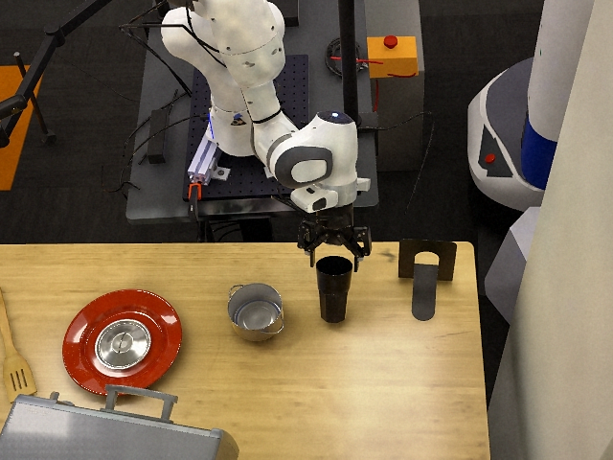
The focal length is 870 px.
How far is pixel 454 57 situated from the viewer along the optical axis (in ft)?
10.729

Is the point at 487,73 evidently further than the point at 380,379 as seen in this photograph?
Yes

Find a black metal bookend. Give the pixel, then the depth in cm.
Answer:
(427, 286), 190.5 cm

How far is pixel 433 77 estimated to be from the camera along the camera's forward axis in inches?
126.88

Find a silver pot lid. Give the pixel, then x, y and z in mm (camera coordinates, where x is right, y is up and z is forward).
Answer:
(126, 348), at (-384, -253, 1862)

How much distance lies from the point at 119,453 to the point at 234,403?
34.8 centimetres

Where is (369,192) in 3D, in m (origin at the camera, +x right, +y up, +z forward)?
(0.148, 0.089, 2.052)

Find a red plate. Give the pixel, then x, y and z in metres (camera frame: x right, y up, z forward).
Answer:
(163, 316), at (-0.311, -0.188, 1.893)

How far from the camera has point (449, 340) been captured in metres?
1.826

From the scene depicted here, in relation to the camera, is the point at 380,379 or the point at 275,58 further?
the point at 380,379

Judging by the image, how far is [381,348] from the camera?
1.828 metres

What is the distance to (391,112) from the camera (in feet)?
9.007

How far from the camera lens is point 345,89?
2039 millimetres

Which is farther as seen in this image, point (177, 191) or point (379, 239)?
point (379, 239)

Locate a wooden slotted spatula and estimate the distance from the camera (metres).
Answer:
(11, 368), 1.860 metres

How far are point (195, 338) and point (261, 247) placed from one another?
26.7 centimetres

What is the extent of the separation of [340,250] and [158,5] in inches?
28.42

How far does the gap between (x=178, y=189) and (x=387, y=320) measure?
610 millimetres

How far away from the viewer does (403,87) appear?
2.652 m

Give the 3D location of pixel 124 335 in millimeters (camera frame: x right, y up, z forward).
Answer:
(-391, -228, 1877)

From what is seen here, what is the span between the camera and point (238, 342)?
73.33 inches

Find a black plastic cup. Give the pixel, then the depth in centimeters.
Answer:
(329,294), 180.7 centimeters
